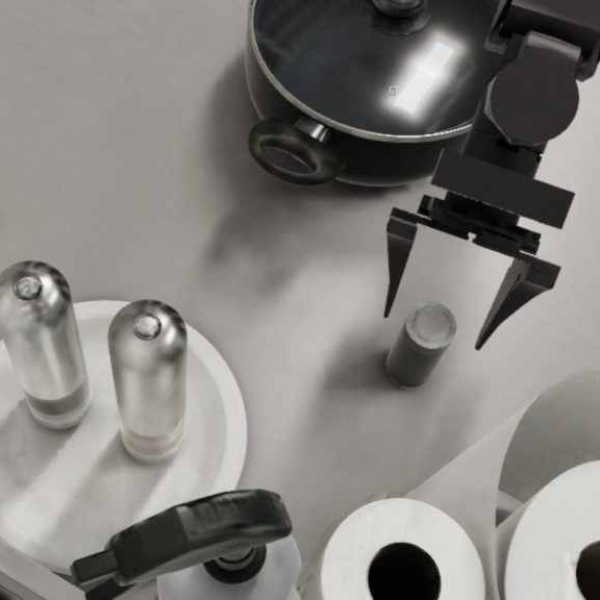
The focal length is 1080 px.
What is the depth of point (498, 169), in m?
0.704
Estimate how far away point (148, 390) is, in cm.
71.5
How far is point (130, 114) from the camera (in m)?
1.009
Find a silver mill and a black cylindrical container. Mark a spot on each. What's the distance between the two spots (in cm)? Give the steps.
Silver mill: at (50, 413), depth ≈ 83.6 cm
Black cylindrical container: at (415, 373), depth ≈ 89.0 cm
Difference across the image ≈ 28.9 cm
Depth difference = 89.0 - 83.6 = 5.4 cm
Total distance = sqrt(difference across the image^2 + depth difference^2) = sqrt(28.9^2 + 5.4^2) = 29.4 cm
